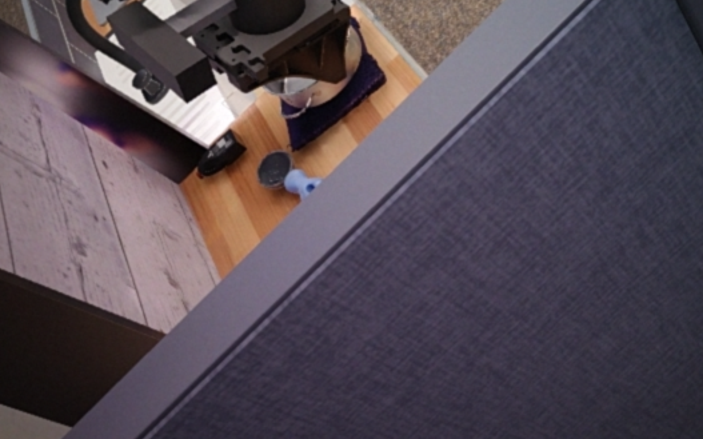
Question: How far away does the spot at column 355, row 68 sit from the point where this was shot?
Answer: 29.2 in

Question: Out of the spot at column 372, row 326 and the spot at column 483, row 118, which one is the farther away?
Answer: The spot at column 372, row 326

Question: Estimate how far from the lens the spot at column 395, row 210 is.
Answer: 13.4 in

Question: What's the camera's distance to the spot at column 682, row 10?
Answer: 13.5 in

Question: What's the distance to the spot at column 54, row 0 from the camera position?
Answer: 44.2 in

